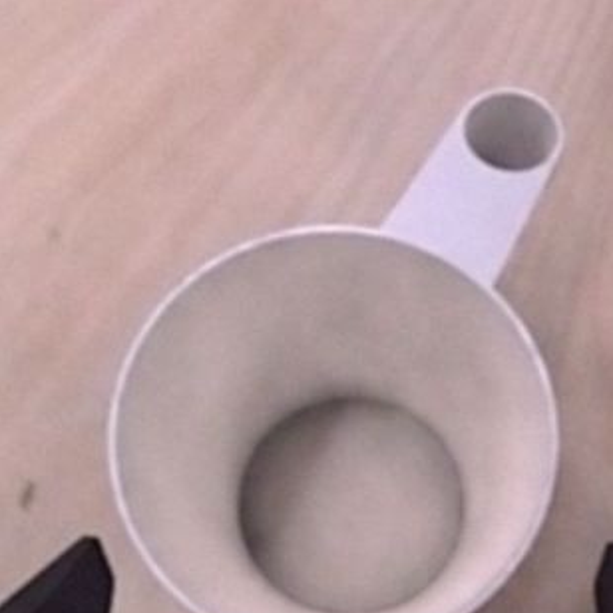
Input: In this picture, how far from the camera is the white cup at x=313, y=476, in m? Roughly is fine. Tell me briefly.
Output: The white cup at x=313, y=476 sits 0.21 meters from the camera.
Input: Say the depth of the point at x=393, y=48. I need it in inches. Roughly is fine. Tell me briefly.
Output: The depth of the point at x=393, y=48 is 11 inches.
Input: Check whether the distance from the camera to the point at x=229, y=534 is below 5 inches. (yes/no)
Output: no
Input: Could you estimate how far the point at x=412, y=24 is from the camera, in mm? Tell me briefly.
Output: The point at x=412, y=24 sits 275 millimeters from the camera.
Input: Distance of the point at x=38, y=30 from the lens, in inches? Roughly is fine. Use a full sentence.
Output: Relative to the camera, the point at x=38, y=30 sits at a depth of 12 inches.
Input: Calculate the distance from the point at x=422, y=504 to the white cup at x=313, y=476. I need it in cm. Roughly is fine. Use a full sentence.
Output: In the real scene, the point at x=422, y=504 and the white cup at x=313, y=476 are separated by 3 centimeters, point to point.
